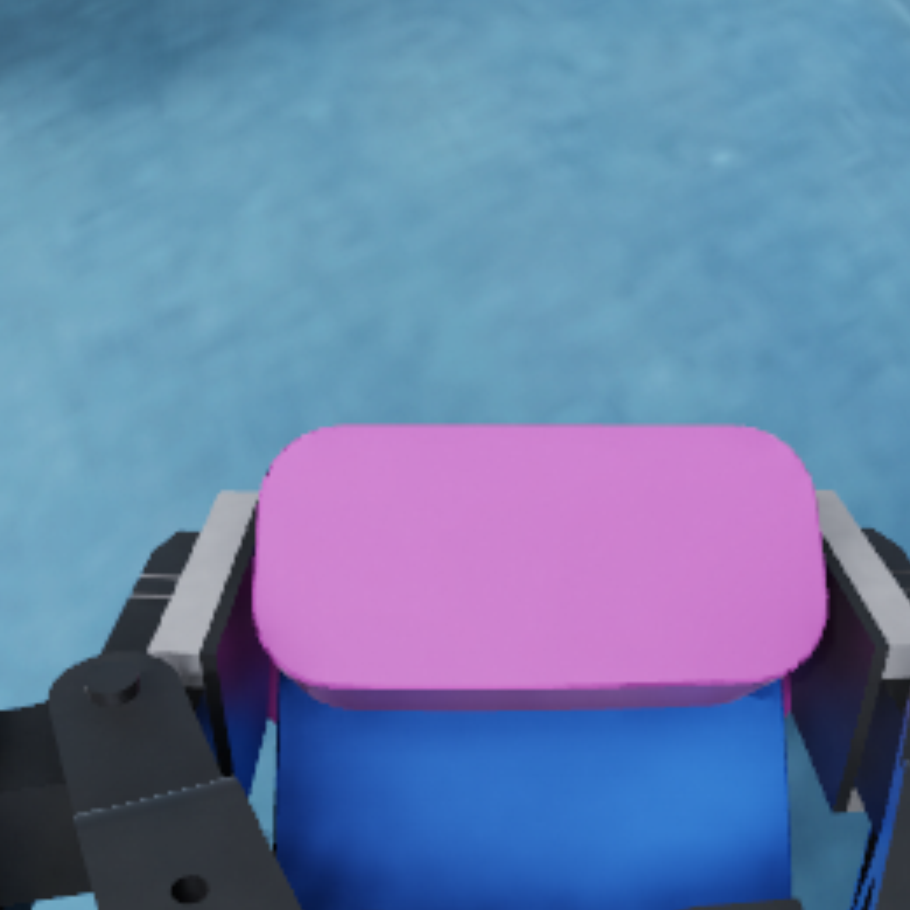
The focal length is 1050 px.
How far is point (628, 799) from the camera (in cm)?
11.3
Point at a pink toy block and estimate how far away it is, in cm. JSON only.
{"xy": [687, 586], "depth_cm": 10.4}
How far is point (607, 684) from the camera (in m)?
0.10
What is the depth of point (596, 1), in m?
0.27
